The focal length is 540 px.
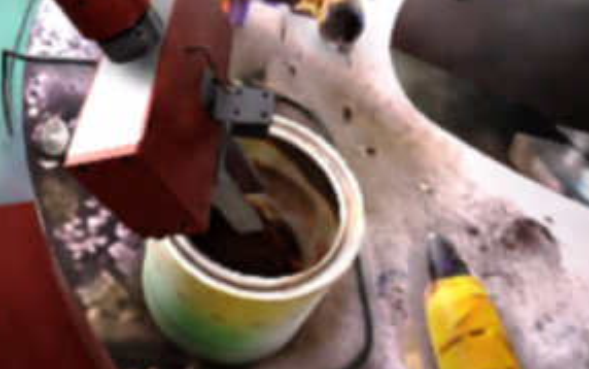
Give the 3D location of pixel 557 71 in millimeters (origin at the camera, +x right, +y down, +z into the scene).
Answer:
(784, -350, 1770)

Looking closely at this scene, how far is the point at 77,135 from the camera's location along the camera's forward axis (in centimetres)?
25.1

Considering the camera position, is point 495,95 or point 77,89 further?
point 495,95

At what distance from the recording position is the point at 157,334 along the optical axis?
482 millimetres

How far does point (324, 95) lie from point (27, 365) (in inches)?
20.30

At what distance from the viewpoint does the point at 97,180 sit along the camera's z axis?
0.819ft

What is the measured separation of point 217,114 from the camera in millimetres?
316

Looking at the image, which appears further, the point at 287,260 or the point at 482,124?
the point at 482,124

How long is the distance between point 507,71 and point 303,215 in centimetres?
138.6

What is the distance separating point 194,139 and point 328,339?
0.303 m

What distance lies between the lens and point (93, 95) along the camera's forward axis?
26.4cm

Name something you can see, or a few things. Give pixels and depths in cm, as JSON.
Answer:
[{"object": "yellow drill", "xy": [472, 330], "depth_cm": 50.4}]

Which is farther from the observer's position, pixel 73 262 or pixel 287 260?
pixel 287 260

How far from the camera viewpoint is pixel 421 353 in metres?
0.545

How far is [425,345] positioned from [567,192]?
462 mm

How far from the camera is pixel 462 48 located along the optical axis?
1.722 metres

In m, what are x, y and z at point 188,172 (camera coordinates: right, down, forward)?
(-0.055, -0.006, 0.276)

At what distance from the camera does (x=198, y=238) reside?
539mm
